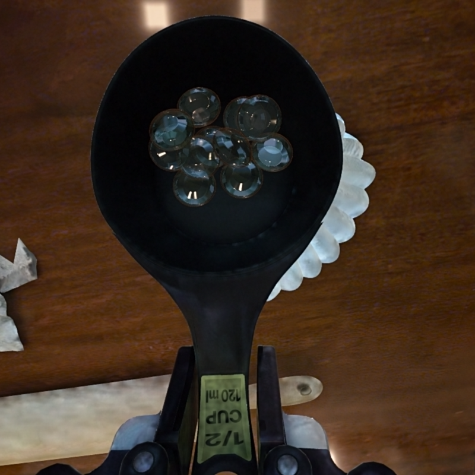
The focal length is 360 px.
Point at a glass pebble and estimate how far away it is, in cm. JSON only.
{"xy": [171, 124], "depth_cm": 13.6}
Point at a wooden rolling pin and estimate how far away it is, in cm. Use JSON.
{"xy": [85, 415], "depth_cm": 30.7}
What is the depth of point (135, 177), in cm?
14.0
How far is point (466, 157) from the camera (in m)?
0.26
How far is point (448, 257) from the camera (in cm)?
29.3
